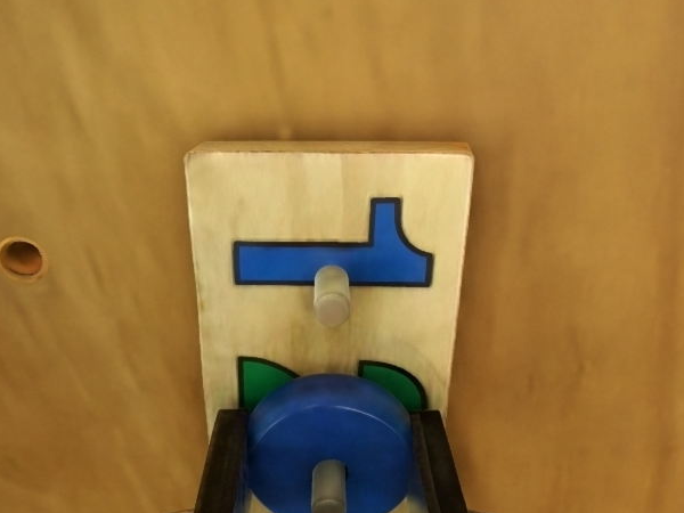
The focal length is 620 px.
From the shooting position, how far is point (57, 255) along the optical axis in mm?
133

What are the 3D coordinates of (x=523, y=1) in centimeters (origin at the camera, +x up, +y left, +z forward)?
(4.7, -3.3, 11.2)

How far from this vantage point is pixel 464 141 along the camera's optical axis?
4.89 inches

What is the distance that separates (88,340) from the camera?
0.14 metres

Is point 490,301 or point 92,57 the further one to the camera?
point 490,301

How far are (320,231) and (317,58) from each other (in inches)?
1.29

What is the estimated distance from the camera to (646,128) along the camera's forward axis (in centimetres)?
12.4

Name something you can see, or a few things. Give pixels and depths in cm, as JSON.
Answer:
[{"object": "blue disk", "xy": [310, 432], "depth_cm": 12.7}]

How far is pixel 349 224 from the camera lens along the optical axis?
119mm

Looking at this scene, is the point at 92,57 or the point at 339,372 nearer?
the point at 92,57

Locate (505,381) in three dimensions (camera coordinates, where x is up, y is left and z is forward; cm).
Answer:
(-3.0, -3.9, 15.3)

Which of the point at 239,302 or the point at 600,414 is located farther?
the point at 600,414

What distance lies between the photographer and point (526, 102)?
121 millimetres

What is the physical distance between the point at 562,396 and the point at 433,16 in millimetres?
96

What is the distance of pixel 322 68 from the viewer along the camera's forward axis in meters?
0.12

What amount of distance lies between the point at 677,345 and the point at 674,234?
3.0cm

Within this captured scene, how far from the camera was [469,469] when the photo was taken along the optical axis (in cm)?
16.6

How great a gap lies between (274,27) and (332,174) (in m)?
0.03
